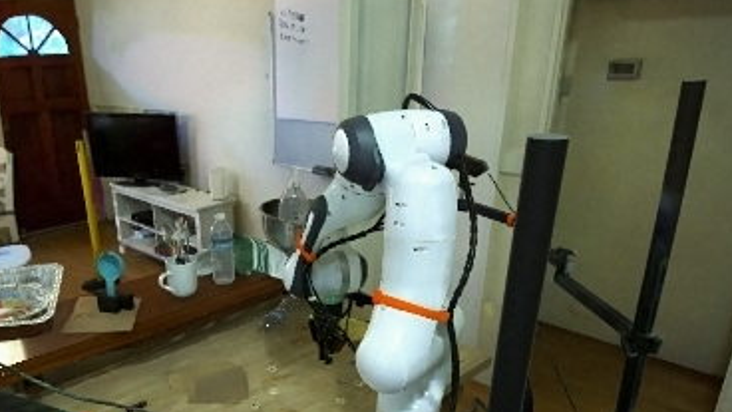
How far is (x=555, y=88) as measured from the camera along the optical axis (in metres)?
2.591

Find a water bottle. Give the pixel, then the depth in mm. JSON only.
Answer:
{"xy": [223, 277], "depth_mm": 1553}

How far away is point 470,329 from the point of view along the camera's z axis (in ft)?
10.598

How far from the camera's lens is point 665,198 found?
969 mm

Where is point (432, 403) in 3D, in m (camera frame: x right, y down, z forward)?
(0.106, 0.341, 0.976)

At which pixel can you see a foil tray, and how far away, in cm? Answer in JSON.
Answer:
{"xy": [54, 271], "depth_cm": 143.3}

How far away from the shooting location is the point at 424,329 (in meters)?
0.894

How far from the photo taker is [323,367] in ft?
4.799

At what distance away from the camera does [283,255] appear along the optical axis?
1.704m

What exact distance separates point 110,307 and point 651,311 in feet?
3.789

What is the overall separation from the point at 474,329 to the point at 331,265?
2.178 meters

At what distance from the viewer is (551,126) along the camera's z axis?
8.675 ft

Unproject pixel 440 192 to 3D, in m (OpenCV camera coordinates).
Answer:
(0.098, -0.014, 0.872)

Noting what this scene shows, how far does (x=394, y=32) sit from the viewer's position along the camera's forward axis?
230.6 cm
